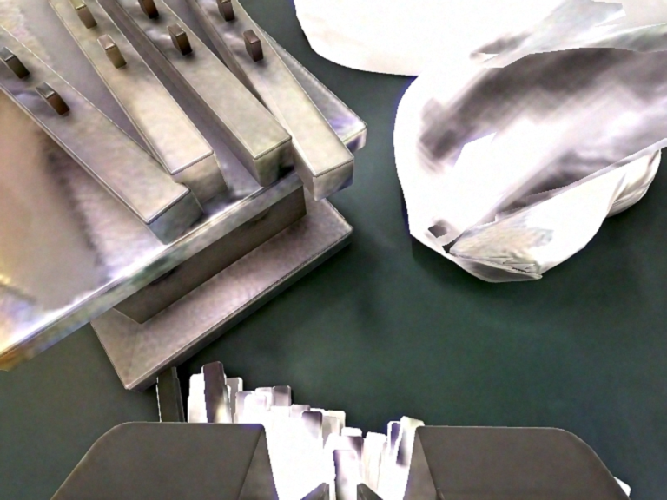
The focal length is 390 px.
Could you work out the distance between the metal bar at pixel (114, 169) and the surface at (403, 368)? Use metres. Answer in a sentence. They're about 0.173m apart.
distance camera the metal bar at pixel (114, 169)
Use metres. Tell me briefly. Estimated at 0.129m.
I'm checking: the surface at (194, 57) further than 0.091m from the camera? yes
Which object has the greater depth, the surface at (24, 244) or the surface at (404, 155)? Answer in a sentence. It's the surface at (404, 155).
